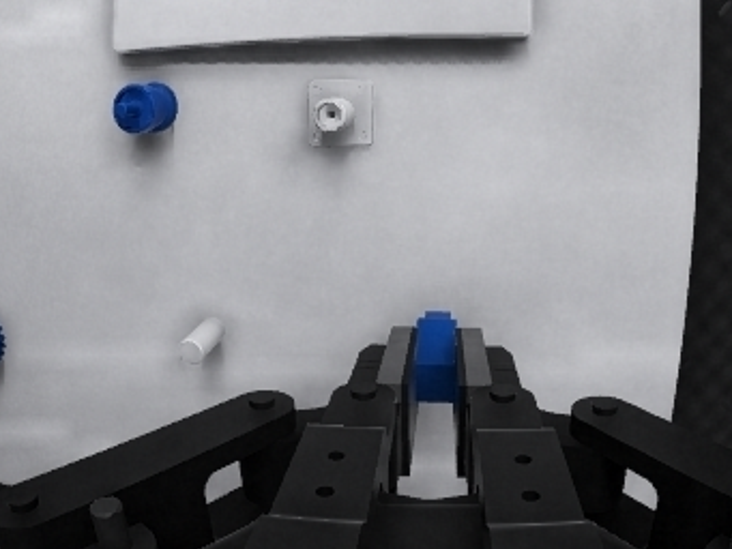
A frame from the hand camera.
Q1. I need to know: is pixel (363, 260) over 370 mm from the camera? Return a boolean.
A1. false

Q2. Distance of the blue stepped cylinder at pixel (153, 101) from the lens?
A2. 159 mm

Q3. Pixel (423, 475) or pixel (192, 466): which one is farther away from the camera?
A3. pixel (423, 475)

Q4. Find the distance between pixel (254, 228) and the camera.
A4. 181 mm

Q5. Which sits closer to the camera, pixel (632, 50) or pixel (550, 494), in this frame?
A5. pixel (550, 494)

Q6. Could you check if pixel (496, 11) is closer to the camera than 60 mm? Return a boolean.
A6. false

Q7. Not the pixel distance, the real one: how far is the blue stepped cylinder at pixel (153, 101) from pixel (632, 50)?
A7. 131 mm

